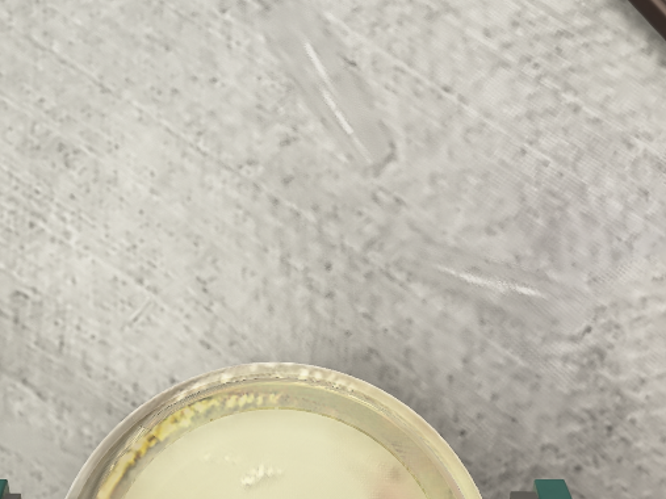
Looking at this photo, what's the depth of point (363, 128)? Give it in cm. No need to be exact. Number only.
21
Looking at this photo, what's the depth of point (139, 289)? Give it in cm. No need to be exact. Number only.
21
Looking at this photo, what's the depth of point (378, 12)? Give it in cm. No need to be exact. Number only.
22
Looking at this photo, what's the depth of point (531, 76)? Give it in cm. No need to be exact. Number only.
22
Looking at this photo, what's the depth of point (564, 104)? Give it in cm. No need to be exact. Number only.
22
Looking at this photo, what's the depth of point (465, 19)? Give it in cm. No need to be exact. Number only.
22
